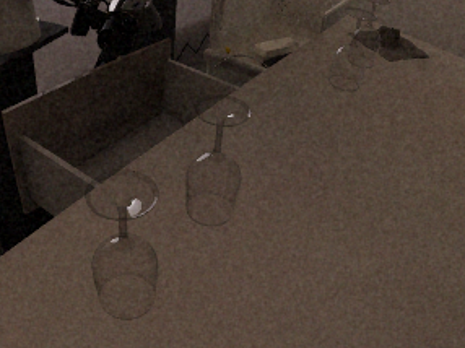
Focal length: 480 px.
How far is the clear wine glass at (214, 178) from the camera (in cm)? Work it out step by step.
Real span ≈ 13.7 cm
Endpoints: (209, 226), (224, 94)
Span in pixels = √((224 - 209)² + (226 - 94)²) = 133 px
Distance = focal length · real span / span in pixels = 480 · 13.7 / 133 = 49.4 cm
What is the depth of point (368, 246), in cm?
49.0
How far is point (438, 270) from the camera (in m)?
0.465
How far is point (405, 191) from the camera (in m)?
0.564
